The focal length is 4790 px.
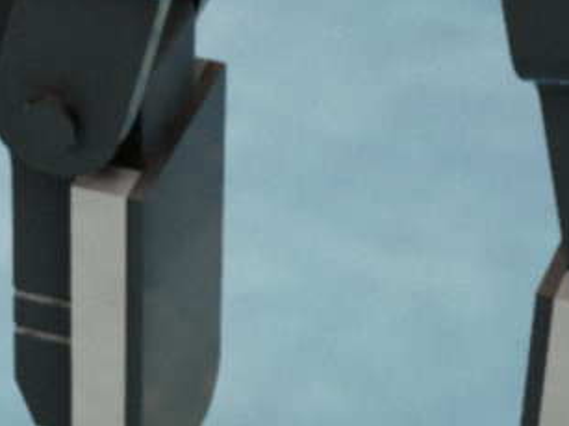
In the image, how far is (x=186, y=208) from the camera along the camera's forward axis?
42.2cm

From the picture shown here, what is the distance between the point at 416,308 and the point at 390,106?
0.157ft

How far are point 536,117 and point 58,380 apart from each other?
29.7 centimetres

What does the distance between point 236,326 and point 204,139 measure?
0.256 meters

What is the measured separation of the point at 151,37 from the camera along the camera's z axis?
0.397 m

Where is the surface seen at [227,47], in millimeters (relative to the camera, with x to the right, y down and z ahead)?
(-9, -25, 731)

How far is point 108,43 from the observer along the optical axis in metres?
0.398

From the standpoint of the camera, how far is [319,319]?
2.232 feet

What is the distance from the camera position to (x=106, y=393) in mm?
422

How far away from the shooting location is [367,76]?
0.726m

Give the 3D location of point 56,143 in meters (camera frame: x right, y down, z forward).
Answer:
(-0.019, -0.006, 0.404)

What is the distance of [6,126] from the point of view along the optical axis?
407 millimetres

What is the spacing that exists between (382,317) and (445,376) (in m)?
0.015

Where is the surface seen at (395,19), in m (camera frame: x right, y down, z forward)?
(0.017, -0.030, 0.738)

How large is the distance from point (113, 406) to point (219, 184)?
0.023m

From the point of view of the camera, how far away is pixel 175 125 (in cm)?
41.7

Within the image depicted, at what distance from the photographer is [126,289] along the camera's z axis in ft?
1.359
